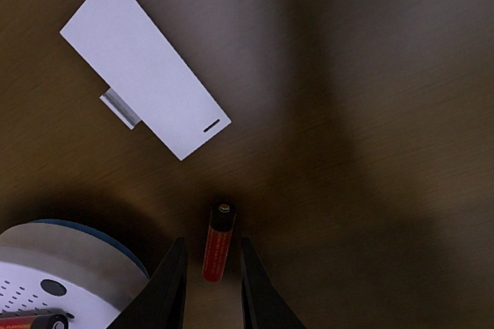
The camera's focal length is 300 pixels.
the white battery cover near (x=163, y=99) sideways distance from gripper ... 1.6 cm left
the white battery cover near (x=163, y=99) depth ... 10.1 cm
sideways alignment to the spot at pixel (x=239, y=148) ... 1.0 cm right
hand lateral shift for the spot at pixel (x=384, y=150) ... 6.0 cm right
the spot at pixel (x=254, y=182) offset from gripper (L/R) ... 1.6 cm right
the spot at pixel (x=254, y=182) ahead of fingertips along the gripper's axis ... 1.1 cm
